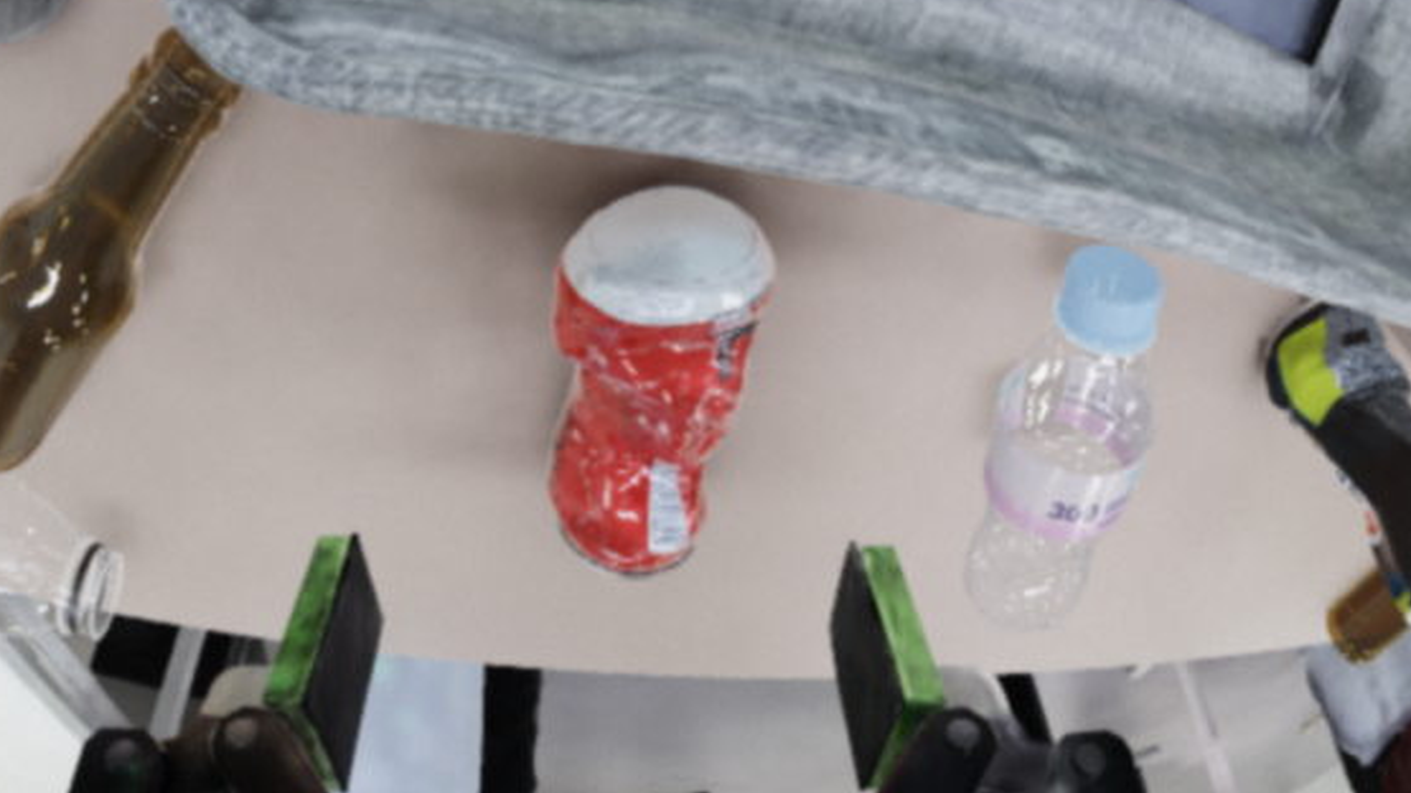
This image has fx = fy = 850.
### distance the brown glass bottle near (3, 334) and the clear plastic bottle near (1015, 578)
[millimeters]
Approx. 348 millimeters.

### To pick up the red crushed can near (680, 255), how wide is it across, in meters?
Approx. 0.048 meters.

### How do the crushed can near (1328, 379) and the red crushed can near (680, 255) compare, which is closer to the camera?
The red crushed can.

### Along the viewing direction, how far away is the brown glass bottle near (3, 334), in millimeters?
Approx. 197 millimeters.

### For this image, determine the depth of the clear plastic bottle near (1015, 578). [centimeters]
Approx. 29.1 centimeters.

